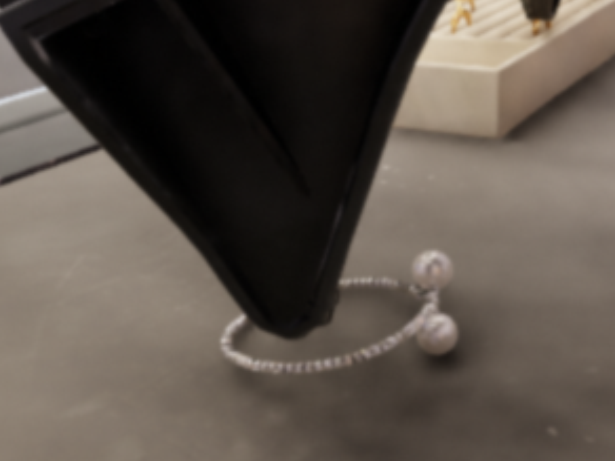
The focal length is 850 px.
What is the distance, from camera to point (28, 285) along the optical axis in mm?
281

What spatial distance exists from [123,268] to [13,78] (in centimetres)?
30.8

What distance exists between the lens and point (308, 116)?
15.4 centimetres

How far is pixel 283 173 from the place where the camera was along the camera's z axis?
0.16m

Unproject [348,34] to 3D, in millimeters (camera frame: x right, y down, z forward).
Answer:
(7, -34, 147)

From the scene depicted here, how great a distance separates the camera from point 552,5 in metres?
0.45

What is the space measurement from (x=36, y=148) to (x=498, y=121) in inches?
8.32

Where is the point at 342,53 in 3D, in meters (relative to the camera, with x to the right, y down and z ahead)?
(0.006, -0.031, 0.149)

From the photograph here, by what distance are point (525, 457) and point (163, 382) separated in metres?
0.09

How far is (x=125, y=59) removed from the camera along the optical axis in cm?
15.0

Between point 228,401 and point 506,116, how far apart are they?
0.20 m

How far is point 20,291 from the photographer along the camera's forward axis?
27.7cm

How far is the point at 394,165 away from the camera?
33.9 centimetres

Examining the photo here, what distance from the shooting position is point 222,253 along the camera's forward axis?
0.16 m
